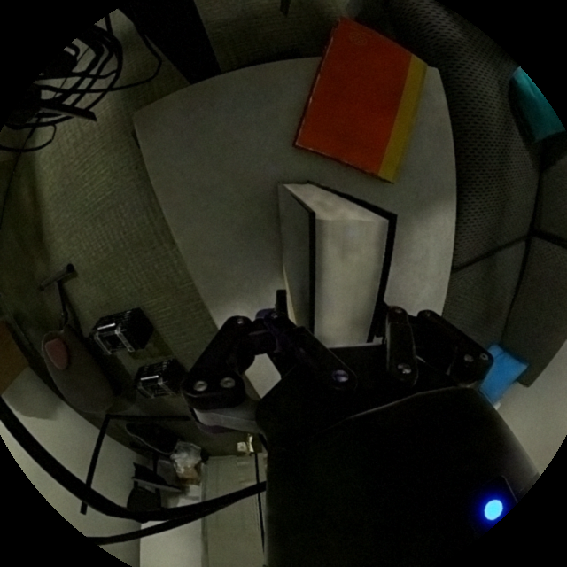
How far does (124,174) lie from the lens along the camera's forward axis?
604 millimetres

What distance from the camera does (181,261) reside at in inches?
31.90

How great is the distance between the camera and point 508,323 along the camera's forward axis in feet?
2.196

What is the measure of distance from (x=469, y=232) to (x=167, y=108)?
0.731 metres

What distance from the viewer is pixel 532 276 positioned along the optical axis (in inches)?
19.61

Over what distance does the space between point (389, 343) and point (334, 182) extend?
11.64 inches

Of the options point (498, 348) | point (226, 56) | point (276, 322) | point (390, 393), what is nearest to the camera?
point (390, 393)

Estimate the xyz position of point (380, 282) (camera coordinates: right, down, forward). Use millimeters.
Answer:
(58, -1, 124)

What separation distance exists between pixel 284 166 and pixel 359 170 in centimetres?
11.8

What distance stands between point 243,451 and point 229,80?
76.97 inches

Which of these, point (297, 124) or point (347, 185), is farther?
point (347, 185)

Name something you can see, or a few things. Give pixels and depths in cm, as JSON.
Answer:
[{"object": "book", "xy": [335, 285], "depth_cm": 12.3}]

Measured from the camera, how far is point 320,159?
29.6cm

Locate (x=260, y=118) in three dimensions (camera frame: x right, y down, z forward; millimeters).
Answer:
(-34, -237, 256)

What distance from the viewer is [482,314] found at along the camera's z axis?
64.4 cm

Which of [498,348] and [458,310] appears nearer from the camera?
[458,310]

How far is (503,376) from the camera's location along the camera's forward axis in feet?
2.062

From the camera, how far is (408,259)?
0.401m
